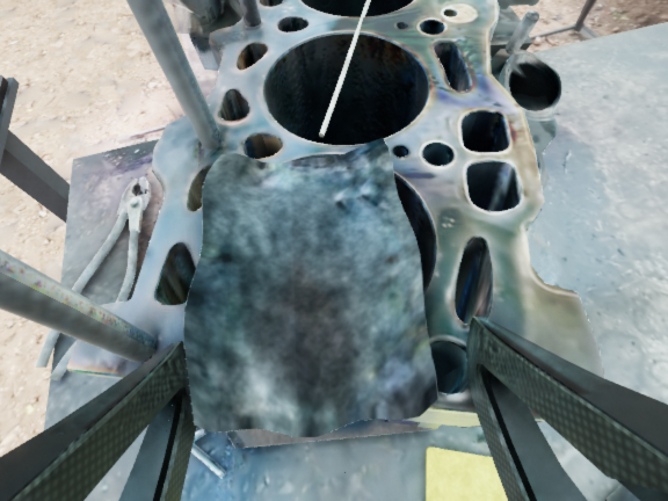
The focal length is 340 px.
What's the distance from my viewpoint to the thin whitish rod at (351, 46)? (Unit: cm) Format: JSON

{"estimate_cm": 16.8}

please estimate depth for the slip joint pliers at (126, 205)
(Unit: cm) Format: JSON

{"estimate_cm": 42.2}

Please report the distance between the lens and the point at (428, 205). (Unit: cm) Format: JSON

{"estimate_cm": 12.5}

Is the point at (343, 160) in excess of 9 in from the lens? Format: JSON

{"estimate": false}

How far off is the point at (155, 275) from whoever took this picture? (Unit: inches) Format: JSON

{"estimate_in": 4.6}

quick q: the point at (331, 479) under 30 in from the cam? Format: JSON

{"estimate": true}

